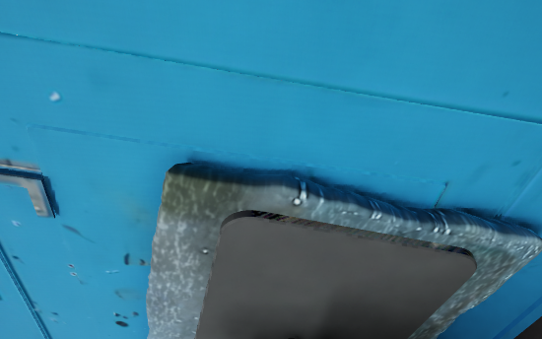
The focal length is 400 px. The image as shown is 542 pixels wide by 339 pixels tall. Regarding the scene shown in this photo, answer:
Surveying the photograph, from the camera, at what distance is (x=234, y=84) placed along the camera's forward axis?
85 millimetres

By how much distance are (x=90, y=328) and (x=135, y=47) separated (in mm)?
125

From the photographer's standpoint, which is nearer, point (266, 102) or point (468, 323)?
point (266, 102)

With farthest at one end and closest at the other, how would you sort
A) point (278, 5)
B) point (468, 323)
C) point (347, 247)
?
point (468, 323), point (347, 247), point (278, 5)

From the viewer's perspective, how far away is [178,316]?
0.430 feet

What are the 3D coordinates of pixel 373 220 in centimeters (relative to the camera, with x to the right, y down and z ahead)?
(2.5, 1.2, 9.6)

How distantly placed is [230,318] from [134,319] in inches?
1.88

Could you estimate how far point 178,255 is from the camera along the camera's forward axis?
0.356 feet

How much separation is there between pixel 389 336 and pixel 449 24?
0.102m

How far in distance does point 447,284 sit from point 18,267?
5.19 inches

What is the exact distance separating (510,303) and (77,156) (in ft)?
0.481

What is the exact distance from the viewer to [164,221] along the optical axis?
0.326ft

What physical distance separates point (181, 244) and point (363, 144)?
53mm

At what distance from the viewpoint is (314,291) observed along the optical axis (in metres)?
0.113

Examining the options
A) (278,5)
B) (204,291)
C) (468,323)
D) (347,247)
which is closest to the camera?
(278,5)

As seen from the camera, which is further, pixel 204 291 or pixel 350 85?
pixel 204 291

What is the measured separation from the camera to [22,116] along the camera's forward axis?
0.306ft

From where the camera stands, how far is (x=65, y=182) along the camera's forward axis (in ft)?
0.346

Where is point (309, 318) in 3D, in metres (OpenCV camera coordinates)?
(0.012, 0.047, 0.124)

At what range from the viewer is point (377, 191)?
10.3cm

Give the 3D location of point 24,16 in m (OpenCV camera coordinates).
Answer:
(-0.044, -0.027, 0.077)

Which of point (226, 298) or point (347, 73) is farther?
point (226, 298)

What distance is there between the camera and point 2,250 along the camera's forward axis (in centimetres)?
12.7
